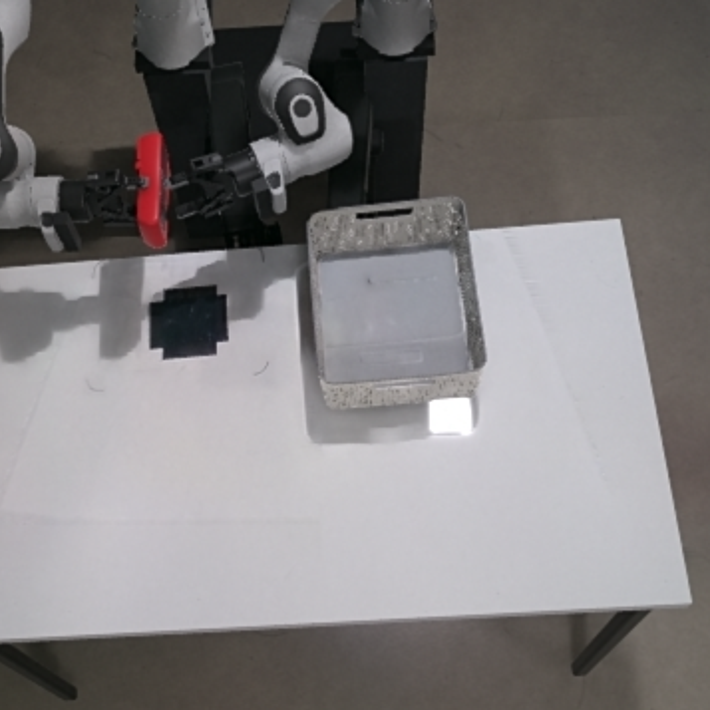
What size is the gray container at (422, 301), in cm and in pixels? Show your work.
Physical span ≈ 38.5 cm
Edges: (385, 203), (406, 403)
Span in the image = √((406 − 385)² + (403 − 203)²) = 201 px
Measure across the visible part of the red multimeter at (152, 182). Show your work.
Physical span ≈ 20.1 cm
Edges: (152, 133), (152, 246)
Span in the image = 246 − 133 = 113 px
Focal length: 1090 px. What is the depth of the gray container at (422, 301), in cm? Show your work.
Depth = focal length × physical span ÷ span in the image = 1090 × 38.5 ÷ 201 = 208.8 cm
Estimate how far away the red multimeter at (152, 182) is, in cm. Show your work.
Depth = focal length × physical span ÷ span in the image = 1090 × 20.1 ÷ 113 = 193.9 cm
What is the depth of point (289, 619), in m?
1.89
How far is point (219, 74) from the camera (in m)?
2.58
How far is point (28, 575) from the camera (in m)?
1.97
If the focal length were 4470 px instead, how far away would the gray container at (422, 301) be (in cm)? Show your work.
Depth = focal length × physical span ÷ span in the image = 4470 × 38.5 ÷ 201 = 856.2 cm
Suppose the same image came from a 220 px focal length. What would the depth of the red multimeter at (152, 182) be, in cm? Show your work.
Depth = focal length × physical span ÷ span in the image = 220 × 20.1 ÷ 113 = 39.1 cm
